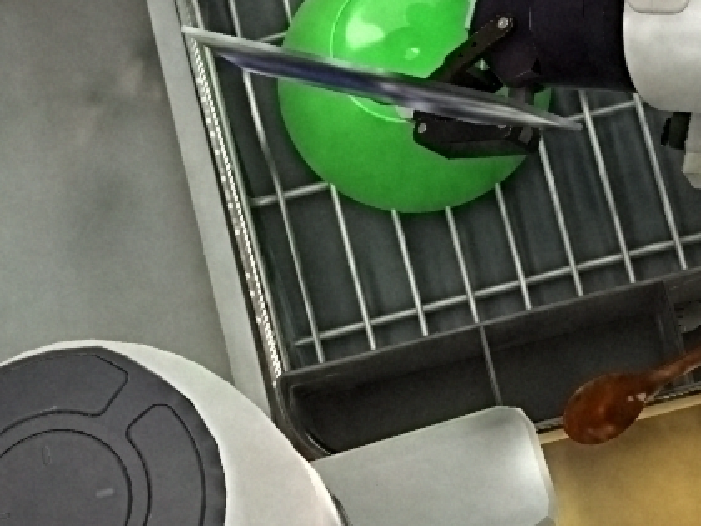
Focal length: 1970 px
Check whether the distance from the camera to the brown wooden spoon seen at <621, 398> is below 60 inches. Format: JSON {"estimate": true}
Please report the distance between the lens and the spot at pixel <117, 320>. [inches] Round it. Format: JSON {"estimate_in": 46}
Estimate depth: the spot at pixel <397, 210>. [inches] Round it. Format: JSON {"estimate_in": 44}
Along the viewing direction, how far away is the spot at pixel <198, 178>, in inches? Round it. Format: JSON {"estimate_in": 42}
